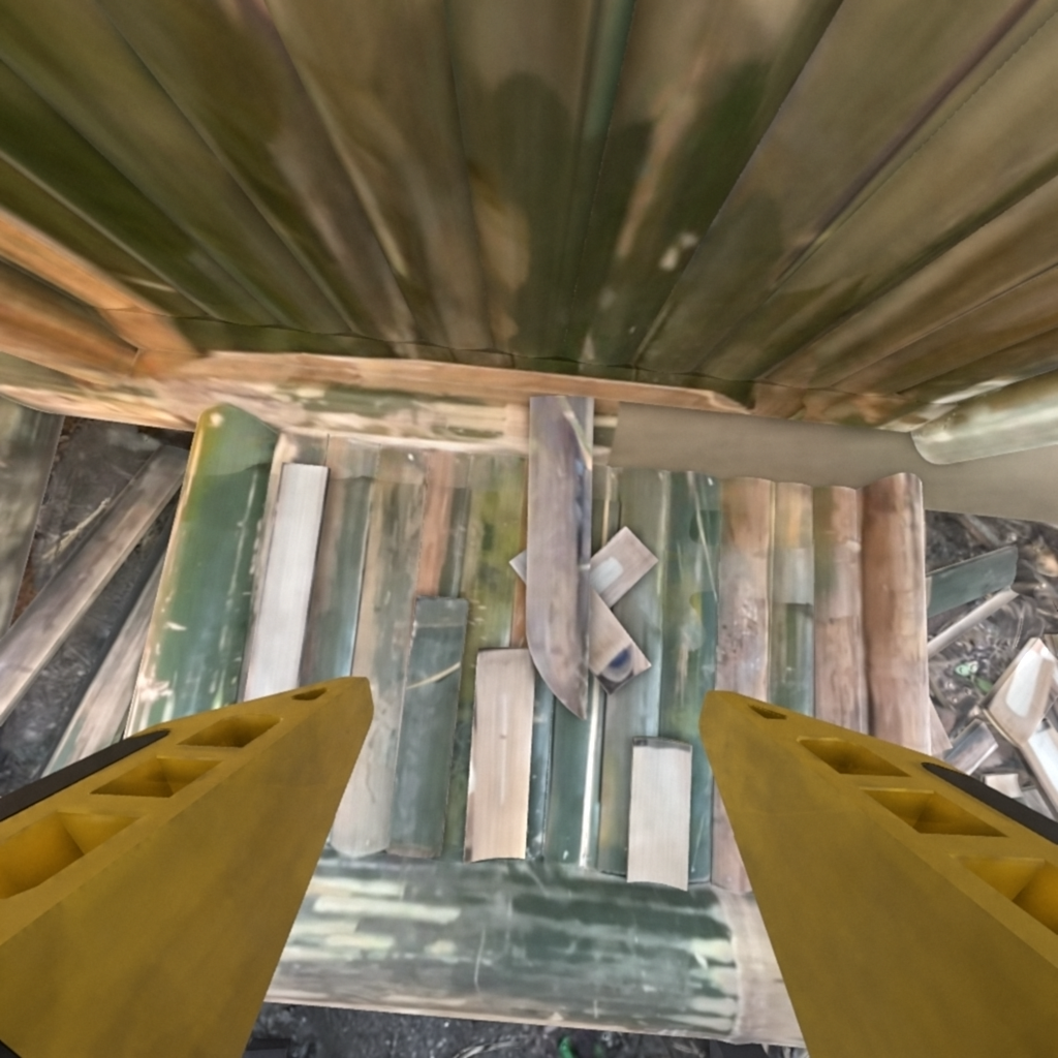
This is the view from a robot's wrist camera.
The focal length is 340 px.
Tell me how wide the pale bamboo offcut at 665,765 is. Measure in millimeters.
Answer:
52 mm.
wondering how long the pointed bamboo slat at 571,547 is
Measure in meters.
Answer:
0.260 m.
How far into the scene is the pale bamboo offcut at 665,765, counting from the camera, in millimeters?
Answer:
305 mm.
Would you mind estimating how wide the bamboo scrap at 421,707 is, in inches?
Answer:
1.9 in.
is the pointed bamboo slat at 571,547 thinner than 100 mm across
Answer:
Yes.
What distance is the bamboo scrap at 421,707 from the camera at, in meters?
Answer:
0.301 m.
